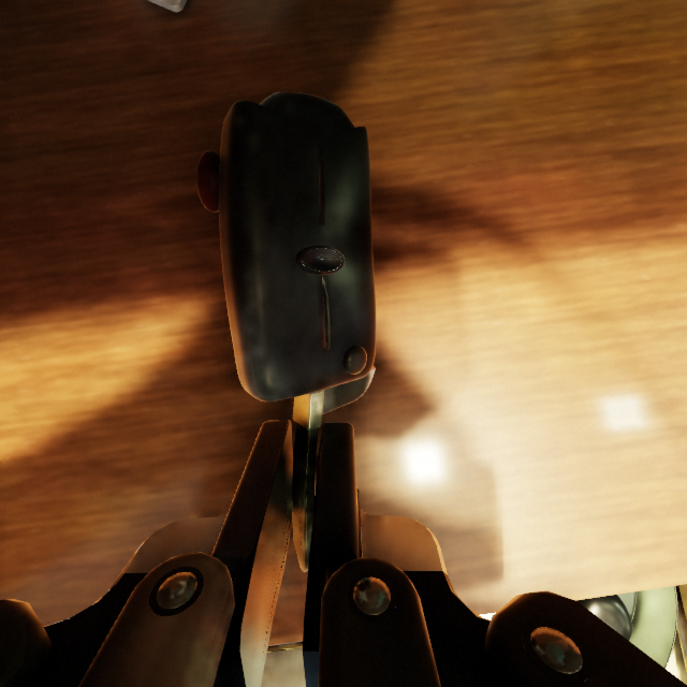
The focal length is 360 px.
(1) Quick sanity check: the black flip key at (310, 318) more than 30 mm out from the camera?
Solution: Yes.
(2) I'm wondering how far the black flip key at (310, 318) is from pixel (219, 487).
Solution: 54 mm.
(3) Find the real distance, not the image one, between pixel (199, 428) and pixel (378, 488).
Solution: 49 mm.
(4) Is pixel (219, 487) less than 70 mm away from where the picture was taken?
Solution: No.
(5) Camera-to-pixel (585, 40) range?
Solution: 104 mm.
(6) How far from the camera would you say pixel (249, 158) is?
Solution: 62 mm.
(7) Camera distance of pixel (128, 556)?
Solution: 91 mm.
(8) Work out how far pixel (378, 488) is from the camera's viewpoint.
Solution: 92 mm.
